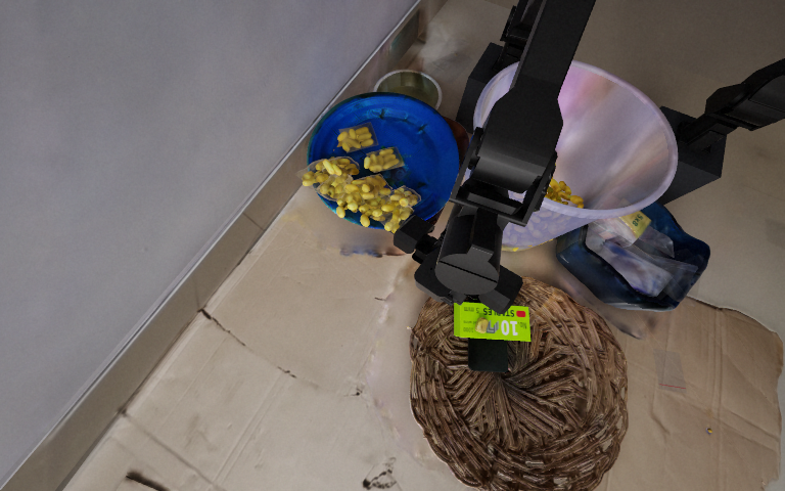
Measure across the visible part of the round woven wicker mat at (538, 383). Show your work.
Actual span: about 41.5 cm
Opposite edges: (410, 386), (627, 382)
Span in the image = sqrt((627 - 410)^2 + (386 - 382)^2) = 217 px
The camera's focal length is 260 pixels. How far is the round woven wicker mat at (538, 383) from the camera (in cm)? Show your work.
Depth = focal length * actual span / span in the image = 260 * 41.5 / 217 = 49.7 cm
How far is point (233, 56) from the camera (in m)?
0.390
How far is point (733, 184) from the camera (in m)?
0.706
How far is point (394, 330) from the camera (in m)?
0.562
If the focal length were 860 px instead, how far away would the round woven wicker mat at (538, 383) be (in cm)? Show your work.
Depth = focal length * actual span / span in the image = 860 * 41.5 / 217 = 164.5 cm
